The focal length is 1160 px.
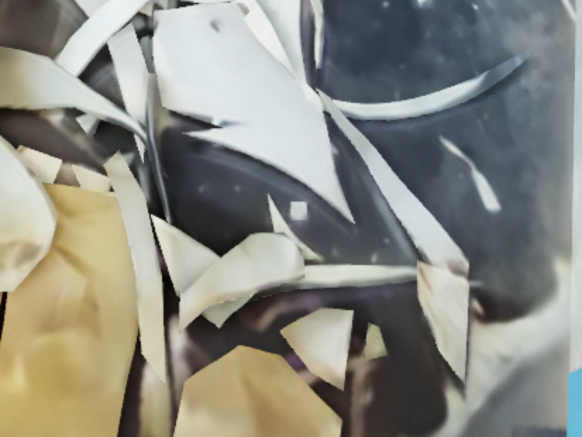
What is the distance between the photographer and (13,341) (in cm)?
66.2

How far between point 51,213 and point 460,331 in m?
0.25

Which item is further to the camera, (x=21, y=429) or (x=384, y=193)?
(x=384, y=193)

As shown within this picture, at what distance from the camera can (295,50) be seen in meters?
0.74

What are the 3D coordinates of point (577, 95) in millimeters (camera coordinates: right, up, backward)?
(191, 83, -774)

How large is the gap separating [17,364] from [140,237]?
10.2cm

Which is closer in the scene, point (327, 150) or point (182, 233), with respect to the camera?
point (182, 233)

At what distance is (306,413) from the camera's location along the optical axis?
0.68 m

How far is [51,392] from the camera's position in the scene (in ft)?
2.16

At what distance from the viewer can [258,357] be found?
0.69m

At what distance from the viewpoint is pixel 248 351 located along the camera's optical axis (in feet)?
2.25

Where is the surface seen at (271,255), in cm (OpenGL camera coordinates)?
(-1.2, -2.3, -69.8)

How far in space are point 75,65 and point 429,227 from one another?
0.24 meters

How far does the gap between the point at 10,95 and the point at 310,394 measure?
256 mm

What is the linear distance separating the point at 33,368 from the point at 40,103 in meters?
0.16

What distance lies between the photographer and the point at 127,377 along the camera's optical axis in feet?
2.19

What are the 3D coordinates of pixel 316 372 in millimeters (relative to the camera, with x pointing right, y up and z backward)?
(15, -88, -662)

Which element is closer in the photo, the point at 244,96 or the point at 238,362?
the point at 238,362

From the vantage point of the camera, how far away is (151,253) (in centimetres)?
68.7

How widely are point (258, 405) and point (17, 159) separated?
0.667ft

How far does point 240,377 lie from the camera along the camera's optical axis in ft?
2.23
